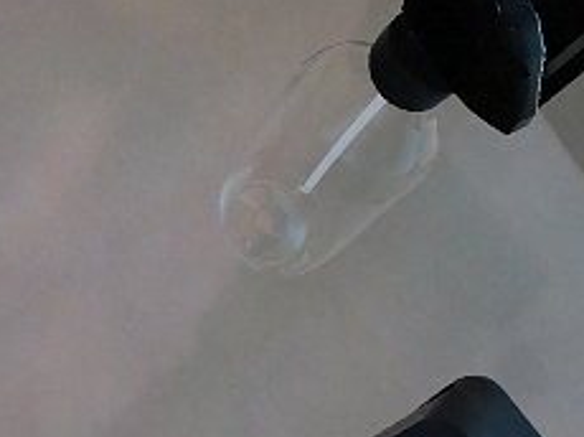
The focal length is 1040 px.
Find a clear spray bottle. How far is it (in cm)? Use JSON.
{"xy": [331, 189], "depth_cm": 37.7}
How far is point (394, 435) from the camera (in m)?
0.148
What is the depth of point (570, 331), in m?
0.499
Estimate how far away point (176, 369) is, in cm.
44.2
